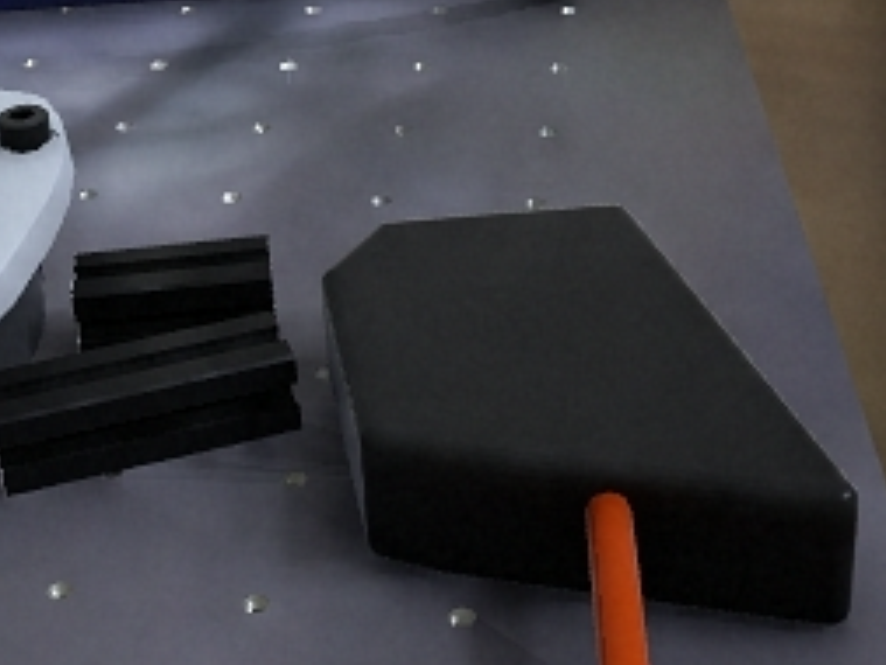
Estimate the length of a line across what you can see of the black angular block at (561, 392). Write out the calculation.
Actual span ≈ 9.4 cm
Edge pixels: (329, 361), (805, 426)
Span in the image = sqrt((805 - 329)^2 + (426 - 361)^2) = 480 px
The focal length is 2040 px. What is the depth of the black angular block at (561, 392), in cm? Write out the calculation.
Distance = focal length * actual span / span in the image = 2040 * 9.4 / 480 = 40.0 cm
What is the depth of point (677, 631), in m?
0.38
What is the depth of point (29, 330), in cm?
48.0
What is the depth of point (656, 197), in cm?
52.1
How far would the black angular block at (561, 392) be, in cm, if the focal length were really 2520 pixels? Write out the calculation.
Distance = focal length * actual span / span in the image = 2520 * 9.4 / 480 = 49.4 cm
